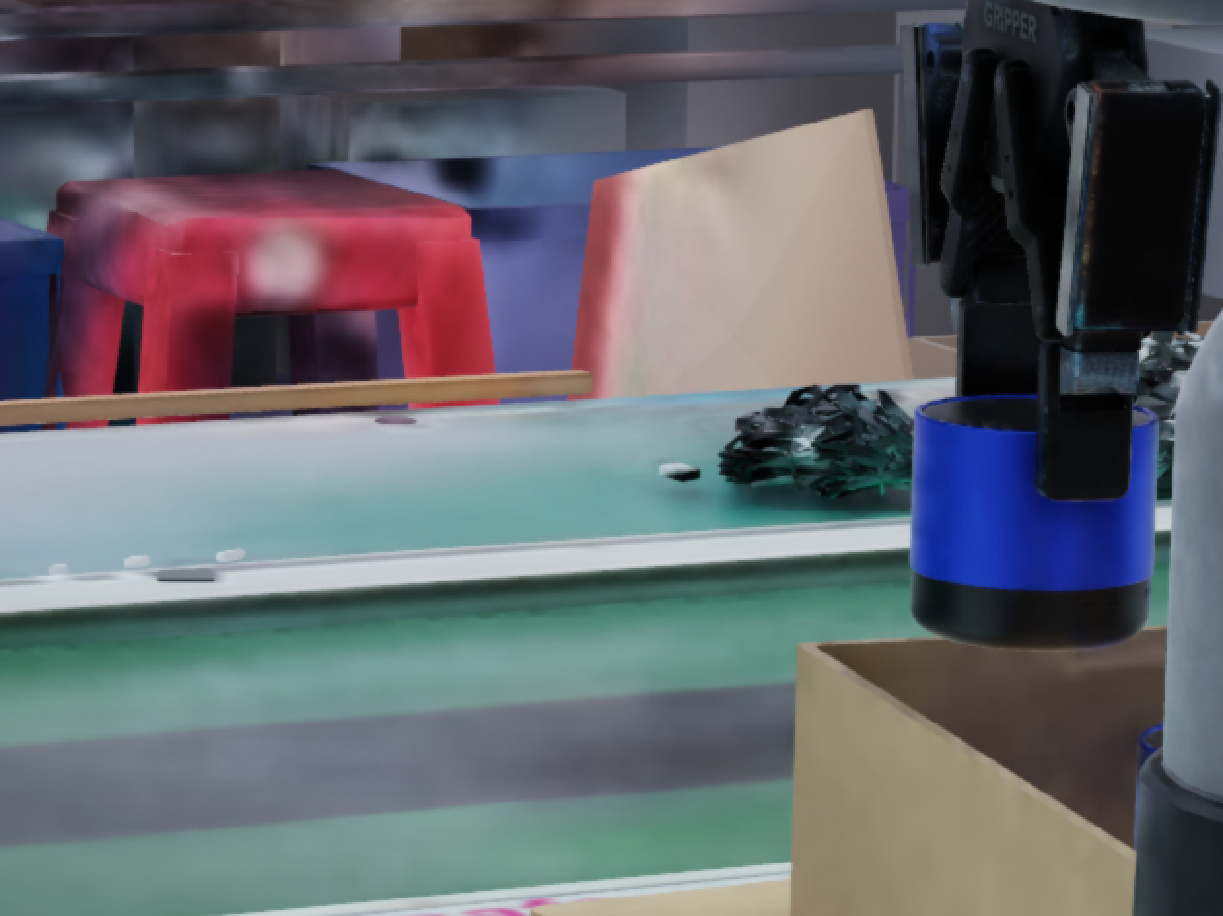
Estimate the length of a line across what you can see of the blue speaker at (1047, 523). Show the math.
Real size ≈ 5.9 cm
Edge pixels: (910, 518), (1154, 527)
Apparent size = √((1154 - 910)² + (527 - 518)²) = 244 px
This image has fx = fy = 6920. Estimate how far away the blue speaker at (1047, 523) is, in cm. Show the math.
Distance from the camera = focal length · real size / apparent size = 6920 · 5.9 / 244 = 167.3 cm
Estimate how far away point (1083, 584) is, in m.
1.65
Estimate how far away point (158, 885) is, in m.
1.87
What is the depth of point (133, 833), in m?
1.93
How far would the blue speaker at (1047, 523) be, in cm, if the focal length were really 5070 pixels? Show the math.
Distance from the camera = focal length · real size / apparent size = 5070 · 5.9 / 244 = 122.6 cm
